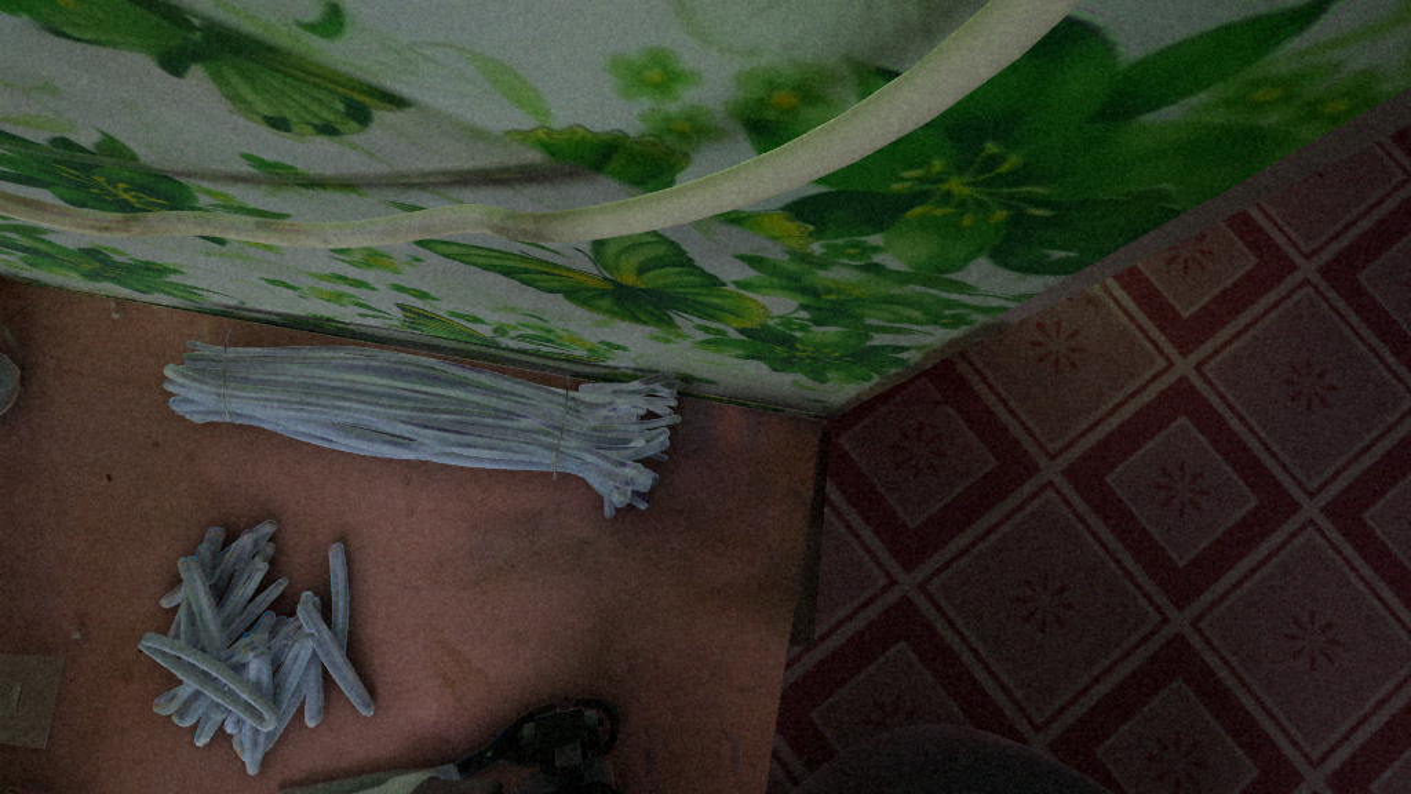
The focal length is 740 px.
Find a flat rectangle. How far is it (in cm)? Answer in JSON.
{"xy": [40, 670], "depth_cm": 46.9}
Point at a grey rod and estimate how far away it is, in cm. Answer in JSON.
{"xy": [243, 549], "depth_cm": 48.1}
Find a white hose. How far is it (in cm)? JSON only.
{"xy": [791, 168], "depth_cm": 12.6}
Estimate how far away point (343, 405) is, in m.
0.456
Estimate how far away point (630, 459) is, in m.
0.460
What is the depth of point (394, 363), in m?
0.467
